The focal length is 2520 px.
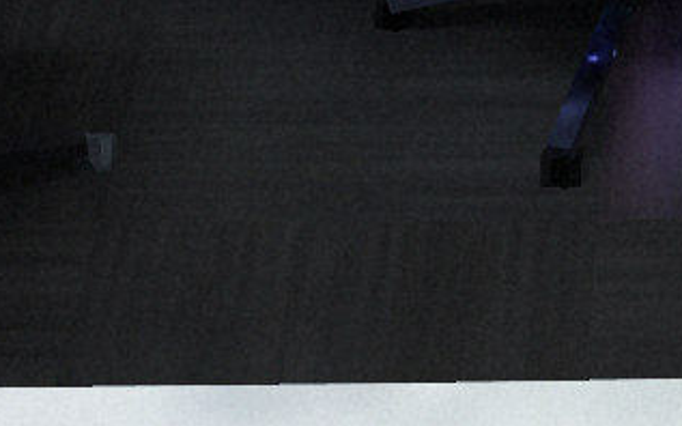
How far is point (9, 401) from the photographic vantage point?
1.492 m

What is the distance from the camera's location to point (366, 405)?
57.05 inches

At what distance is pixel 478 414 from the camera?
1431mm

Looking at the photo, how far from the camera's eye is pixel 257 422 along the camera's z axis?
4.759ft

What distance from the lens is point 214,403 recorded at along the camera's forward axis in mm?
1467

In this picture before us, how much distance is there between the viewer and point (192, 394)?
147.5 centimetres

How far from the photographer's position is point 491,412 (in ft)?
4.695

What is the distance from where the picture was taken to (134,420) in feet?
4.808
